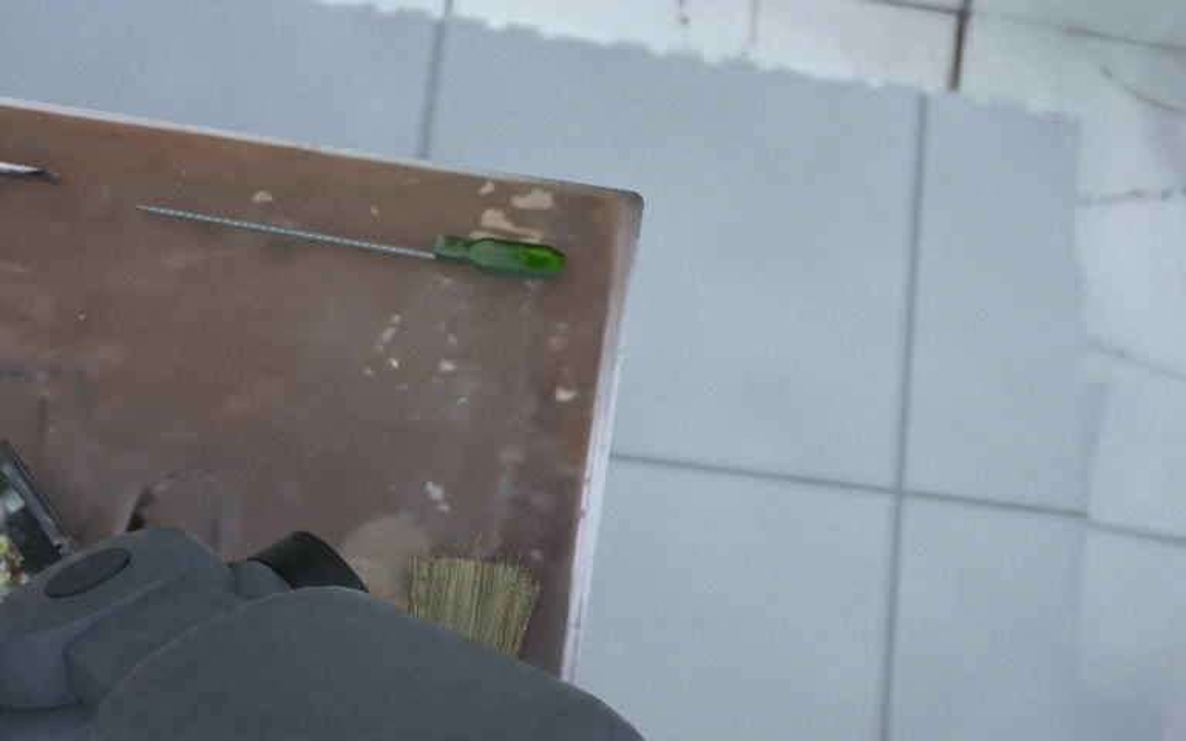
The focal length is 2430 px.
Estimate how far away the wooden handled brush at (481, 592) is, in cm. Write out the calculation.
Real span ≈ 5.2 cm
Endpoints: (411, 562), (529, 614)
Apparent span = √((529 - 411)² + (614 - 562)²) = 129 px
Distance from the camera = focal length · real span / apparent span = 2430 · 5.2 / 129 = 98.0 cm
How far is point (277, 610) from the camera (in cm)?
52.1
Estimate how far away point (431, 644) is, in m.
0.475
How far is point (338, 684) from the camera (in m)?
0.471
